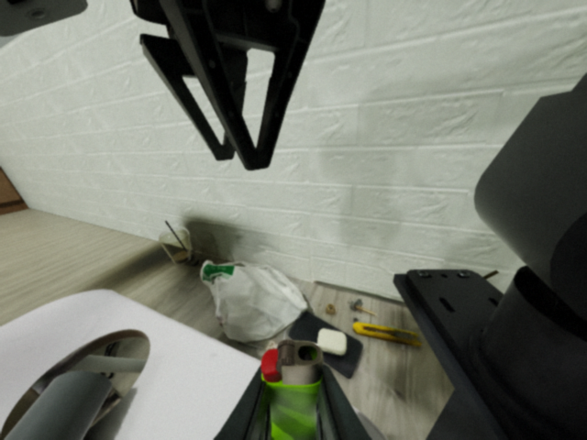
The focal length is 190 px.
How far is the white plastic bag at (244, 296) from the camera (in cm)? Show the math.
Actual size ~ 25.9 cm
Edges: (202, 264), (286, 329)
Apparent size = sqrt((286 - 202)**2 + (329 - 264)**2) = 106 px
Distance = focal length * actual size / apparent size = 190 * 25.9 / 106 = 46.4 cm
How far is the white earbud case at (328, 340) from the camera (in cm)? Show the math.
Actual size ~ 5.8 cm
Edges: (317, 339), (346, 344)
Apparent size = sqrt((346 - 317)**2 + (344 - 339)**2) = 29 px
Distance = focal length * actual size / apparent size = 190 * 5.8 / 29 = 38.0 cm
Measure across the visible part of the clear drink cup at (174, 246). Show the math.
Actual size ~ 13.4 cm
Edges: (174, 227), (174, 263)
Apparent size = 263 - 227 = 36 px
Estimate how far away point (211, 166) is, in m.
0.547
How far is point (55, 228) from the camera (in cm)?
105.9
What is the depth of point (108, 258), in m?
0.756
